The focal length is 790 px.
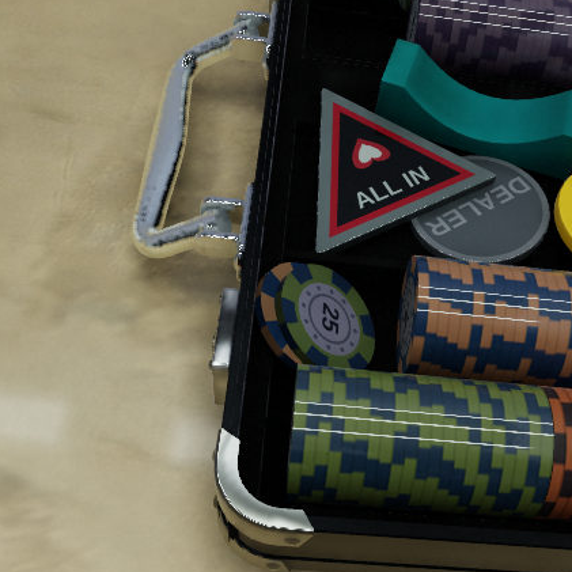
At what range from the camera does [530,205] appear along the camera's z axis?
27.7 cm

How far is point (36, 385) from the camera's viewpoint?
0.835 ft

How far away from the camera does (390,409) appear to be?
206 millimetres

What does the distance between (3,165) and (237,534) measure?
0.17 metres

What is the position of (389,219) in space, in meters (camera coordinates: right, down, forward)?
(0.036, -0.022, 0.272)

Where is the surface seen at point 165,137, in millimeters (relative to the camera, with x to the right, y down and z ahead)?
(-42, -52, 296)

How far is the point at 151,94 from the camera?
33.5 cm

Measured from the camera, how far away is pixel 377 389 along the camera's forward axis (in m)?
0.21

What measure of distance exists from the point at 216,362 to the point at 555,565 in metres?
0.11

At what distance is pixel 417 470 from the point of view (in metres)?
0.20

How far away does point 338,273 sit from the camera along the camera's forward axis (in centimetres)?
26.7

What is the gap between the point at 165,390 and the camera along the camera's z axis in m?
0.26

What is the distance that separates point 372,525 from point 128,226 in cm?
15.1

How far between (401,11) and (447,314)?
0.20 meters

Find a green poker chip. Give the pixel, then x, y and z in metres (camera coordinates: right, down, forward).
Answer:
(328, 319), at (0.014, 0.012, 0.251)
